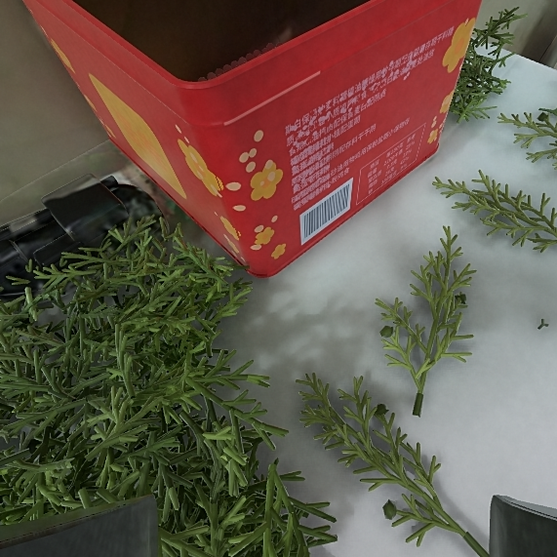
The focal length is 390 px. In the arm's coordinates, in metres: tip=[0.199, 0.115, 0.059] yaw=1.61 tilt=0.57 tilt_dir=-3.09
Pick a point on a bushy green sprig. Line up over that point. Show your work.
Bushy green sprig: at (27, 364)
Spot straight below the gripper: (318, 535)
Offset right in the image ≈ -0.128 m
Offset up in the image ≈ 0.065 m
Image right, in the arm's axes = (cos(yaw), sin(yaw)) = (cos(1.61), sin(1.61)) = (-0.039, 0.999)
Image up, in the arm's axes = (-sin(yaw), cos(yaw)) = (-0.999, -0.039)
Move = offset right * image right + offset up * image up = -0.128 * (-0.039, 0.999) + 0.065 * (-0.999, -0.039) = (-0.060, -0.130) m
Goal = tip + move = (0.199, 0.115) + (-0.060, -0.130) = (0.139, -0.015) m
Length of the move = sqrt((-0.060)^2 + (-0.130)^2) = 0.143 m
Lined up to begin with (within 0.02 m)? 0.143 >= 0.02, so no
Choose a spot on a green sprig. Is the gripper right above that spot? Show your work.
Green sprig: at (443, 349)
Spot straight below the gripper: (318, 535)
Offset right in the image ≈ 0.064 m
Offset up in the image ≈ 0.082 m
Image right, in the arm's axes = (cos(yaw), sin(yaw)) = (cos(1.61), sin(1.61)) = (-0.039, 0.999)
Image up, in the arm's axes = (-sin(yaw), cos(yaw)) = (-0.999, -0.039)
Move = offset right * image right + offset up * image up = 0.064 * (-0.039, 0.999) + 0.082 * (-0.999, -0.039) = (-0.084, 0.061) m
Goal = tip + move = (0.199, 0.115) + (-0.084, 0.061) = (0.115, 0.176) m
Length of the move = sqrt((-0.084)^2 + 0.061^2) = 0.104 m
Lined up (within 0.02 m)? 0.104 >= 0.02, so no
